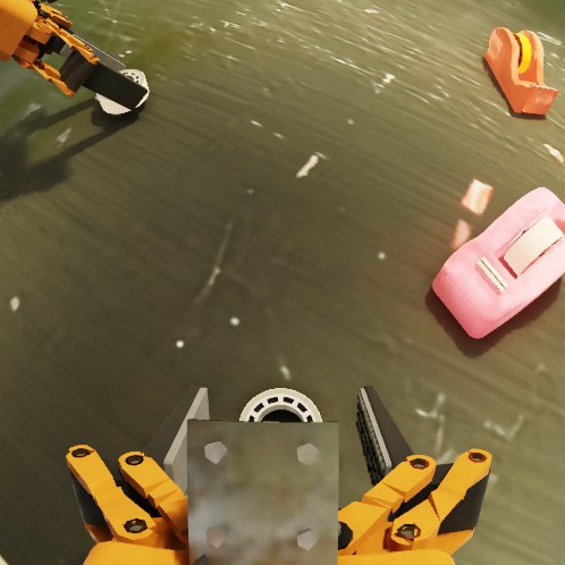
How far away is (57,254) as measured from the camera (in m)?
0.278

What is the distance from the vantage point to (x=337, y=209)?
0.943ft

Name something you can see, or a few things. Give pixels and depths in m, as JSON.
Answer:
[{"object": "pink tape dispenser", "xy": [472, 283], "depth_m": 0.226}, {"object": "white tape roll", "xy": [258, 405], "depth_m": 0.218}, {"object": "orange tape dispenser", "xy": [515, 91], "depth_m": 0.324}]

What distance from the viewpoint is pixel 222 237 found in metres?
0.280

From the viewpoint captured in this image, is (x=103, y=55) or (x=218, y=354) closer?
(x=218, y=354)

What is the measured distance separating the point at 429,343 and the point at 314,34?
32.2 centimetres

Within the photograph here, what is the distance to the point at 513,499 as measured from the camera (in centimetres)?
19.9

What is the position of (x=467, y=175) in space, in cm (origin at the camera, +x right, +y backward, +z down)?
(14.0, -30.0, -8.0)

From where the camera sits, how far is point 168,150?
1.040ft

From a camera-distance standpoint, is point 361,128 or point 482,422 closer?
point 482,422

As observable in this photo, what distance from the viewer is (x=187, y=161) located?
0.311m

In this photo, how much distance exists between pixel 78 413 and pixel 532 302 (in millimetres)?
292

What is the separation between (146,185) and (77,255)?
7.2 cm

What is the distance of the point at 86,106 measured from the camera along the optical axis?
0.349 m

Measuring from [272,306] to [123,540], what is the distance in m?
0.180

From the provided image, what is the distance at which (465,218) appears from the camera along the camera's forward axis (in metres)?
0.282

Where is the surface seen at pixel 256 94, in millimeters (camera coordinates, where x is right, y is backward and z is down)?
(-22, -343, -158)

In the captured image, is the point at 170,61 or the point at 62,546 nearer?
the point at 62,546
